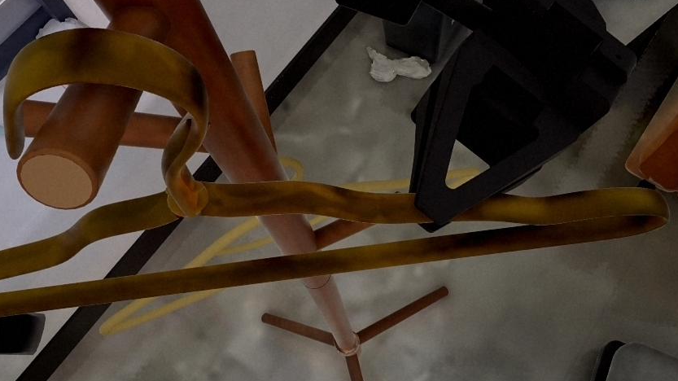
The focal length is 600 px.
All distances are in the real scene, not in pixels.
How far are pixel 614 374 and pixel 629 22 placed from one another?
0.92 meters

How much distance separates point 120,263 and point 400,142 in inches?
27.40

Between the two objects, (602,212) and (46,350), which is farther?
(46,350)

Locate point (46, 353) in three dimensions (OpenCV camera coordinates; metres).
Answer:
(-0.607, 0.340, 1.255)

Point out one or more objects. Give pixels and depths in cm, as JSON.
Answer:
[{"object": "white crumpled paper", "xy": [412, 63], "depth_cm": 150.3}, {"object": "light yellow clothes hanger", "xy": [105, 330], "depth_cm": 56.1}, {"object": "gold clothes hanger", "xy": [93, 45], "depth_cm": 13.9}]

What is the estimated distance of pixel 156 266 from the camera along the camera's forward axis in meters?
1.39

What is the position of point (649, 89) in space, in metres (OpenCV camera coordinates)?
(0.764, -0.247, 1.440)

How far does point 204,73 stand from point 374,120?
1251 mm

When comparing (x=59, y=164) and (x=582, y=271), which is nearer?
(x=59, y=164)

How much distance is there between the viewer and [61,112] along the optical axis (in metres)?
0.14

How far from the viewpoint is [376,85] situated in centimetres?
151.8

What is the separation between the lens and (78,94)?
0.15 metres

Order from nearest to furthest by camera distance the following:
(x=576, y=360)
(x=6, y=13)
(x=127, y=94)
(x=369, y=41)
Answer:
(x=127, y=94) → (x=6, y=13) → (x=576, y=360) → (x=369, y=41)

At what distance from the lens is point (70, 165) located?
13.5 cm

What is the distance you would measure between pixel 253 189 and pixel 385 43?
140.2 cm

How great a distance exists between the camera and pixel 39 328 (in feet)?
3.46

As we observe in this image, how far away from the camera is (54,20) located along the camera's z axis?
3.803ft

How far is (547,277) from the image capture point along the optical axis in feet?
4.23
